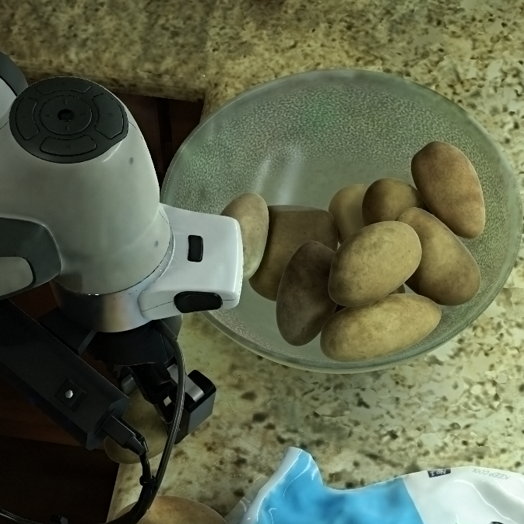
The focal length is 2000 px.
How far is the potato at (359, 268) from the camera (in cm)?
164.7
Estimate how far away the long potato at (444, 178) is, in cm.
167.6
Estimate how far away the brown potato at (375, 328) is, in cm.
163.2
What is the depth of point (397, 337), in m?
1.569
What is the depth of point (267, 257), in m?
1.630
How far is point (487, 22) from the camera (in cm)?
182.7
